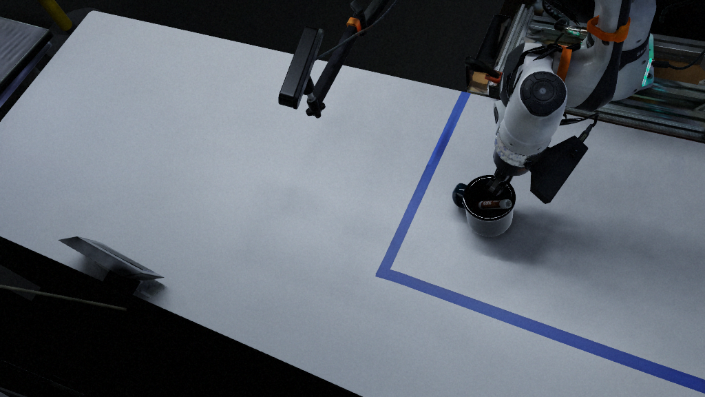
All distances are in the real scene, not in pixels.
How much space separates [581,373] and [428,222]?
42.5 centimetres

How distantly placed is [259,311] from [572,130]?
803mm

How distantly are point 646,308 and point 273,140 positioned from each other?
0.912m

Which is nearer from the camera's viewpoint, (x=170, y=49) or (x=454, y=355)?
(x=454, y=355)

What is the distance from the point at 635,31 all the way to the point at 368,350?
2.659 ft

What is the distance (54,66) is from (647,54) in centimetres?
163.1

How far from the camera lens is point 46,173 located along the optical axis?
5.205 ft

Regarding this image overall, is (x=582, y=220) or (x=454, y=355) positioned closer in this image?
(x=454, y=355)

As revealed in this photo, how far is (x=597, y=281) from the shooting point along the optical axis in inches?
45.41

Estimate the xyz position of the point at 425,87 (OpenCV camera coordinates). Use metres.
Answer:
(0.184, -0.278, 1.475)

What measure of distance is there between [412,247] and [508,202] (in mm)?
228

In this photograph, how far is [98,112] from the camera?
1.664 m

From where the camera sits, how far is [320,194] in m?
1.380

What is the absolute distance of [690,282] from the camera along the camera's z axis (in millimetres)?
1118

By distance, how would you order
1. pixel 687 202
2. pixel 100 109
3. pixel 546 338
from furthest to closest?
pixel 100 109 > pixel 687 202 > pixel 546 338

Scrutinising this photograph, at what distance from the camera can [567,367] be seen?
1087 mm

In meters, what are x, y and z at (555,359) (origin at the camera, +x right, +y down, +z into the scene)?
(0.379, 0.300, 1.098)

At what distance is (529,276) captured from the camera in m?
1.186

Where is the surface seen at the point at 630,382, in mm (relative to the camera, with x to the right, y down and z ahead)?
(498, 328, 1054)

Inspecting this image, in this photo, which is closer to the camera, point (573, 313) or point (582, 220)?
point (573, 313)

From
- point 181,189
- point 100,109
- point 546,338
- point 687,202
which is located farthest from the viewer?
point 100,109

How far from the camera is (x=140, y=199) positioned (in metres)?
1.479

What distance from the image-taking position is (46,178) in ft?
5.177
